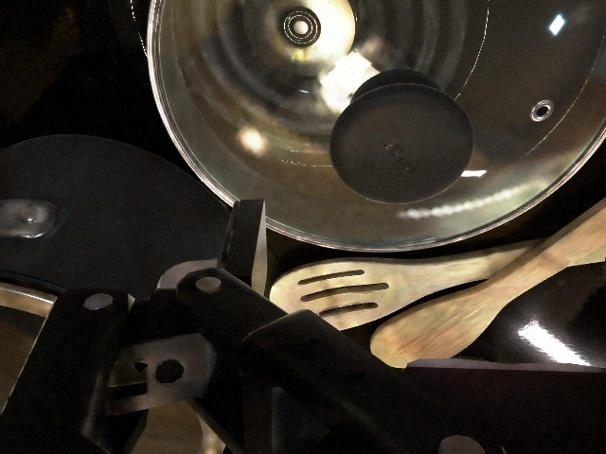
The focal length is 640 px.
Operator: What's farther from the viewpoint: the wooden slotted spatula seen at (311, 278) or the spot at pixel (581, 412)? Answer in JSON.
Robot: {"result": "wooden slotted spatula seen at (311, 278)"}
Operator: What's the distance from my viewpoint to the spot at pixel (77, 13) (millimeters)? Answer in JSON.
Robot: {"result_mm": 314}
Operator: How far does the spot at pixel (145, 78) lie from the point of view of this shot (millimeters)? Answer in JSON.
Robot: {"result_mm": 330}
